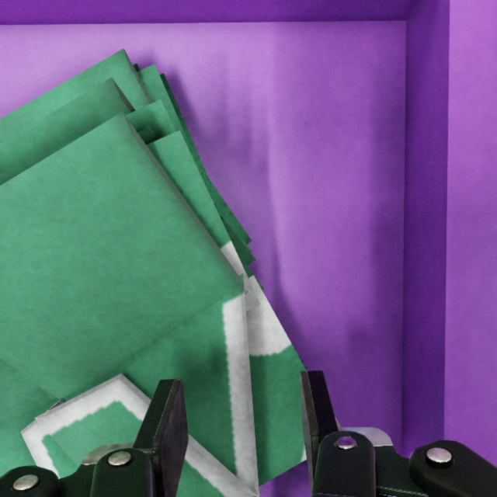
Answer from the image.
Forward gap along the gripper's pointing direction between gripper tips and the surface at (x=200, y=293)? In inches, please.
The forward distance from the fingertips along the approach axis to the surface at (x=200, y=293) is 1.2 in.
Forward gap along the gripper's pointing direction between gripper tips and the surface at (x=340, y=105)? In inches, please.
The forward distance from the fingertips along the approach axis to the surface at (x=340, y=105) is 3.6 in.
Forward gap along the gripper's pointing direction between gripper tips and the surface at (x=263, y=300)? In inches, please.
The forward distance from the fingertips along the approach axis to the surface at (x=263, y=300) is 2.2 in.
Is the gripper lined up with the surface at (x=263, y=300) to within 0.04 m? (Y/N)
Y.
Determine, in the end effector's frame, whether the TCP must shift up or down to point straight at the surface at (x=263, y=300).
In the tool frame, the vertical direction toward the surface at (x=263, y=300) is up.
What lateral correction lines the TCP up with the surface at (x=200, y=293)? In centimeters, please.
Measured left/right from the fingertips, the surface at (x=200, y=293) sits 1.6 cm to the left.
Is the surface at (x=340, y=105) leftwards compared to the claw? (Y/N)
N.
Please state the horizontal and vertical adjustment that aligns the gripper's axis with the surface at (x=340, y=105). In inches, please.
To line the gripper up with the surface at (x=340, y=105) in its own frame, it should move 1.6 in to the right and 3.7 in up.
